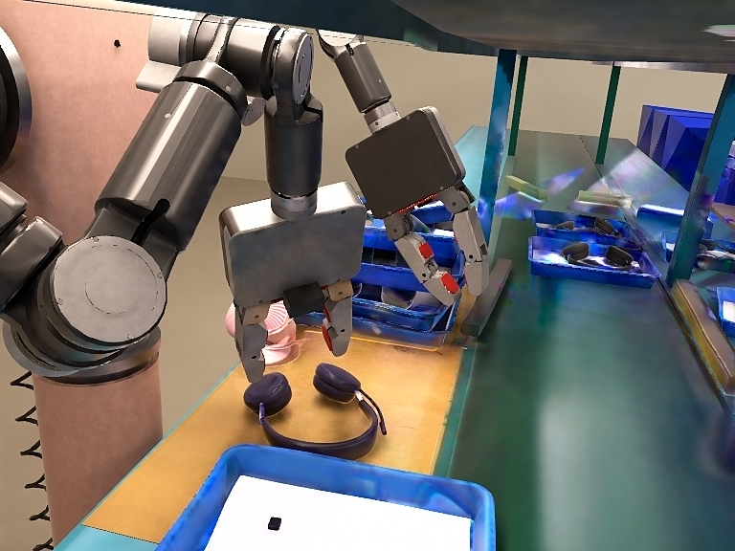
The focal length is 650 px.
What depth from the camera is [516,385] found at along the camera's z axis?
3.346ft

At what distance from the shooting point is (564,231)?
1807 mm

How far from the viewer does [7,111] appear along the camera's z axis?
1.856 feet

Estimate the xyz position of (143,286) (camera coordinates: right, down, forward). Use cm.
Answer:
(-14.7, 0.7, 42.2)

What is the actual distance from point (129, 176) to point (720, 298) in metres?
1.305

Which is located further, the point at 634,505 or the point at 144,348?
the point at 144,348

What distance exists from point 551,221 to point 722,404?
1.081 meters

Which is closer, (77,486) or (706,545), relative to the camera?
(706,545)

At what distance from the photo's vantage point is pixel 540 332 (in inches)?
48.15

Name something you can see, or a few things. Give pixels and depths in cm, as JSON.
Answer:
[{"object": "blue tray", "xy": [481, 529], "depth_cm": 66.2}, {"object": "black headset", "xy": [339, 384], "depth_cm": 89.7}, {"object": "yellow guide bar", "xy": [692, 311], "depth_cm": 129.0}]

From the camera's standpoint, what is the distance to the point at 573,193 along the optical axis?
99.98 inches

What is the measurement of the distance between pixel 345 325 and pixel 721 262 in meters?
1.266

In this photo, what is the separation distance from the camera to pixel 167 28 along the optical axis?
19.93 inches

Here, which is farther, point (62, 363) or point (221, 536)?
point (221, 536)

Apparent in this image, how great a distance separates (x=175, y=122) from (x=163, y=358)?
2363mm

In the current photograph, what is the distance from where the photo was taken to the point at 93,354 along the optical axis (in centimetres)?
42.1

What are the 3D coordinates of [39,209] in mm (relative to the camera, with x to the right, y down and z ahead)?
(-334, -68, 658)

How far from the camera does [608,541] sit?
69.7cm
